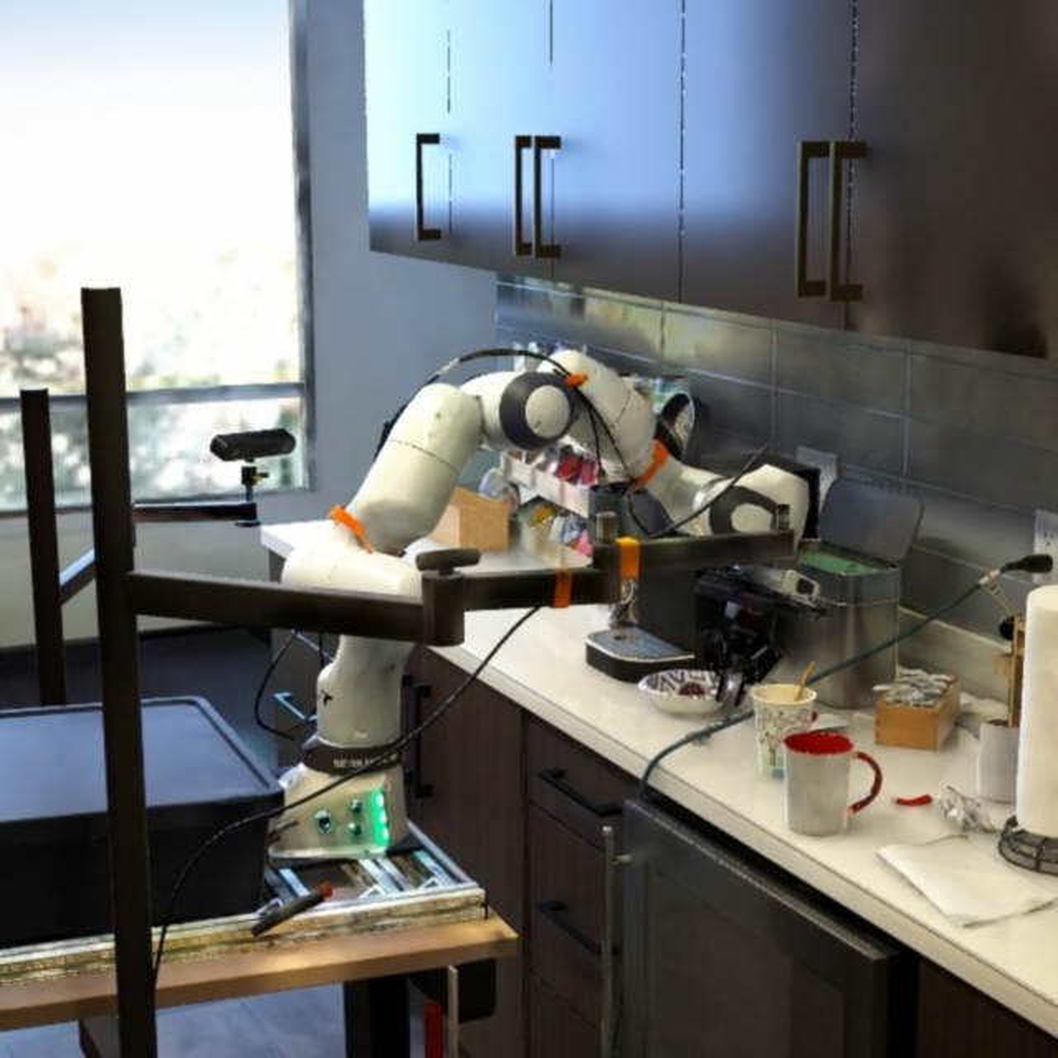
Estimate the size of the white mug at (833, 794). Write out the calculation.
Physical span ≈ 13.0 cm
Edges: (831, 734), (835, 834)
Span in pixels = √((835 − 831)² + (834 − 734)²) = 100 px
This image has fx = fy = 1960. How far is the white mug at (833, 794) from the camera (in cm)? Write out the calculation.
Depth = focal length × physical span ÷ span in pixels = 1960 × 13.0 ÷ 100 = 254.8 cm
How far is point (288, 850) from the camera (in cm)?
254.8
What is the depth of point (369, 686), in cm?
254.1
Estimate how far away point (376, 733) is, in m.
2.562
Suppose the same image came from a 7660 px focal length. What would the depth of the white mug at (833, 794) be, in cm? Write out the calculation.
Depth = focal length × physical span ÷ span in pixels = 7660 × 13.0 ÷ 100 = 995.8 cm
